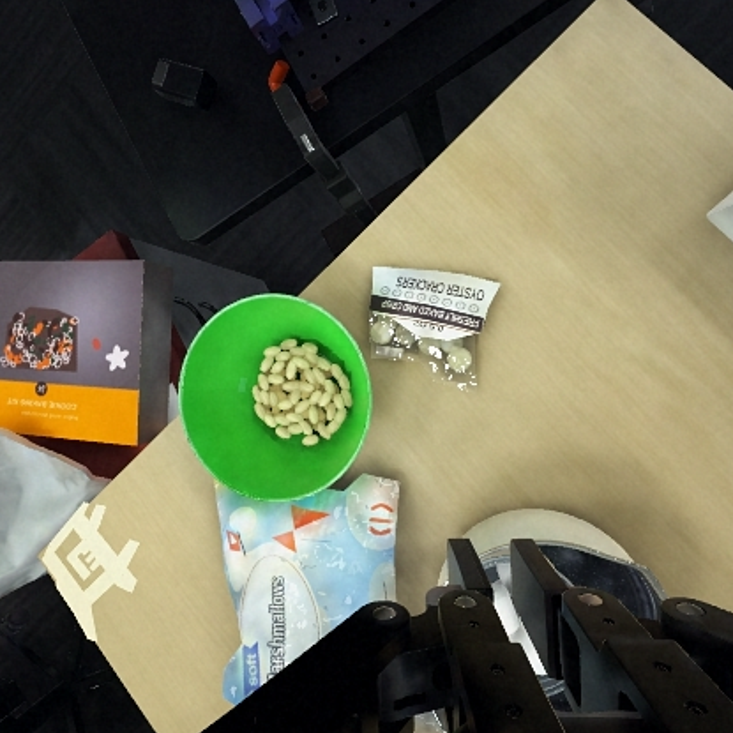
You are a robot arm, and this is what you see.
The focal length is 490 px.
The nearer to the camera, of the spot at pixel (20, 484) and the peanuts @ (320, 394), is the peanuts @ (320, 394).
The nearer to the camera, of the green bowl @ (225, 355) and the spot at pixel (458, 716), is the spot at pixel (458, 716).
The nearer to the camera, of the spot at pixel (380, 638) and the spot at pixel (449, 13), is the spot at pixel (380, 638).
